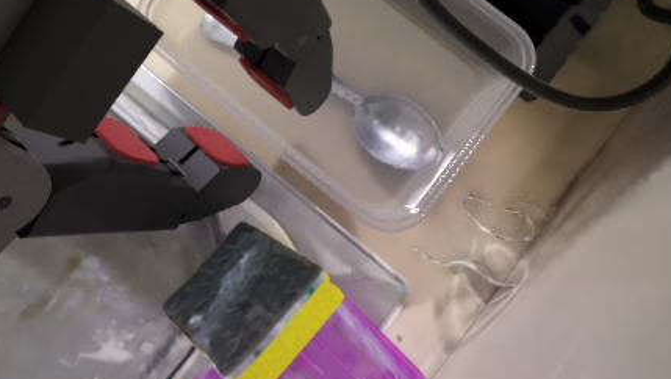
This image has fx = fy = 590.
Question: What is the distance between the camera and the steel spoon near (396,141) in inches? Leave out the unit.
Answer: 14.6

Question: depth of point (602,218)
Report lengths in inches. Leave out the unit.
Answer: 12.1

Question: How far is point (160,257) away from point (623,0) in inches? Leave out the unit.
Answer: 16.0

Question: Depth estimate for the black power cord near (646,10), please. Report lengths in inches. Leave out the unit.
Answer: 14.8

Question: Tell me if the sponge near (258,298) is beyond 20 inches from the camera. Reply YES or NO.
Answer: NO

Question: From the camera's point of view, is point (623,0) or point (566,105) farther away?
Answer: point (623,0)

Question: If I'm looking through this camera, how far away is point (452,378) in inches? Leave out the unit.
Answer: 12.8

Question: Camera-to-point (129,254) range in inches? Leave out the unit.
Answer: 19.6

